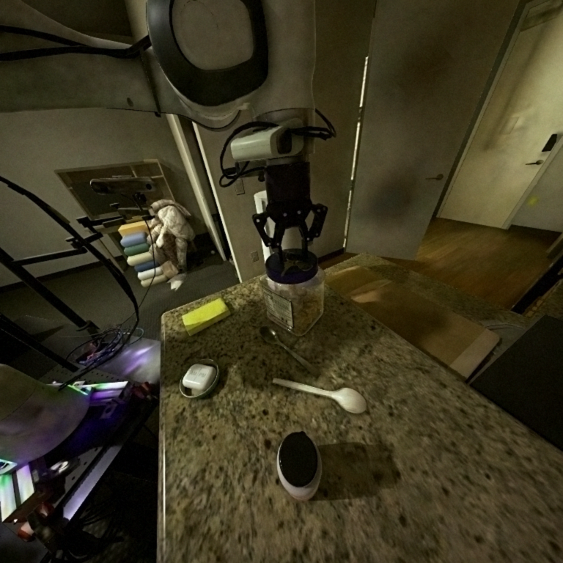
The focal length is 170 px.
Input: Say the depth of the clear plastic jar located at column 283, row 304. [m] Roughly is fine.
Output: 0.38 m
Input: Between the kitchen sponge located at column 197, row 324 and the spot at column 278, row 170, which is further from where the shot was taken?
Output: the kitchen sponge located at column 197, row 324
Input: For this image, determine the depth of the white plastic spoon located at column 341, row 396. [m] Roughly is fine.
Output: 0.30 m
Input: i need the depth for the spot at column 397, row 484
[m] Roughly is fine.
Output: 0.22 m
Input: Please tell me the depth of the spot at column 12, row 95 as seen from the camera. [m] Roughly is fine.
Output: 0.17 m
